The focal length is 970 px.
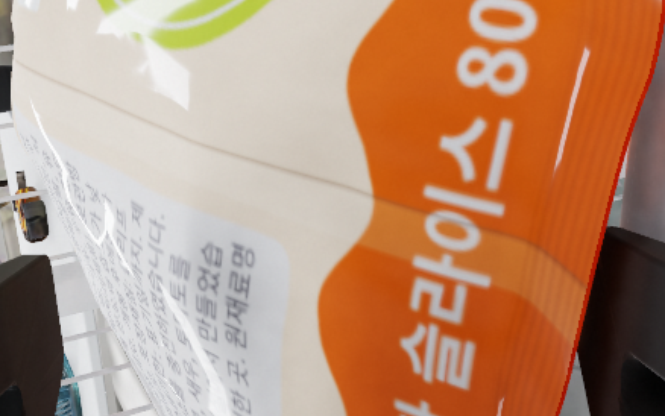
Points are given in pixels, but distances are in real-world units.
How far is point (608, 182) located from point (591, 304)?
0.023 metres

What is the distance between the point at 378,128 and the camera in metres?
0.098

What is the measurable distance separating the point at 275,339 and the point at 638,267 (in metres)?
0.046

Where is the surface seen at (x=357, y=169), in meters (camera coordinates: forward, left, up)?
(0.101, -0.003, 0.004)

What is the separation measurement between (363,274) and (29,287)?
0.034 meters

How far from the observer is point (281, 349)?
11.6 centimetres

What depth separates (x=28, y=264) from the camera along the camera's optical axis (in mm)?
93

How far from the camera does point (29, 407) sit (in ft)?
0.305

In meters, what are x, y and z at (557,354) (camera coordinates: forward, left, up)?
(0.088, -0.020, -0.013)

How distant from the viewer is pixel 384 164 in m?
0.098

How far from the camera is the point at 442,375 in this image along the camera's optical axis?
0.101m

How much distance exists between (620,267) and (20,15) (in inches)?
3.99

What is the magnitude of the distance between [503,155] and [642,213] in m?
0.022

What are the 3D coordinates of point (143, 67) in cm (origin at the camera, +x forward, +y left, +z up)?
(12.1, 2.4, 1.8)

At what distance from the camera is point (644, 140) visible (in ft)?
0.331

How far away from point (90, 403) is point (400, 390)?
135.4 cm

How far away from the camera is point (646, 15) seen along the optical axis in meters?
0.076

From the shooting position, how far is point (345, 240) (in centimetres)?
10.4
